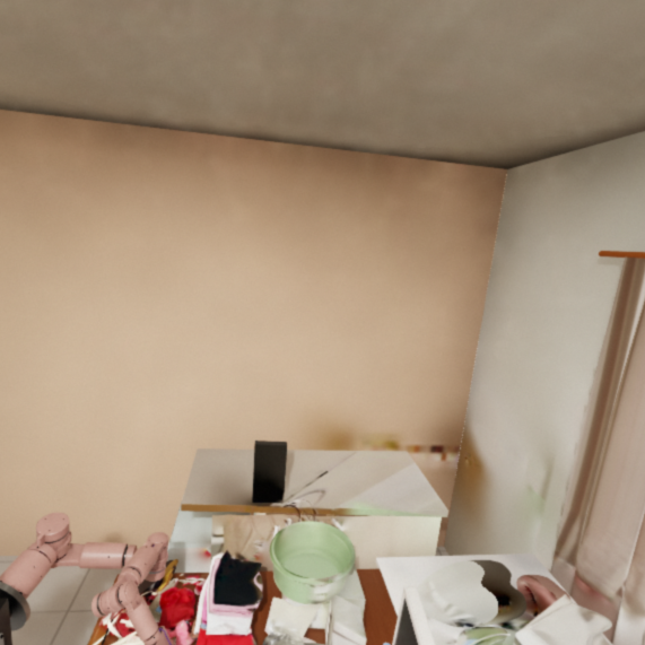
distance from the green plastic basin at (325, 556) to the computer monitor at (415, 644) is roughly 0.63 m
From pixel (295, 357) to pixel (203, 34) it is 1.81 m.
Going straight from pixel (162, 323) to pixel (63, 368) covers 0.64 m.
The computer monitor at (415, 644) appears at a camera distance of 0.95 m.
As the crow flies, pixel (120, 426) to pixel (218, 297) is 1.03 m.
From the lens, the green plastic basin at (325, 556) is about 1.53 m away.
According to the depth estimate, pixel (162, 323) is 2.52 m from the camera.
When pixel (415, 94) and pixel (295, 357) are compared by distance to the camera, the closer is pixel (415, 94).
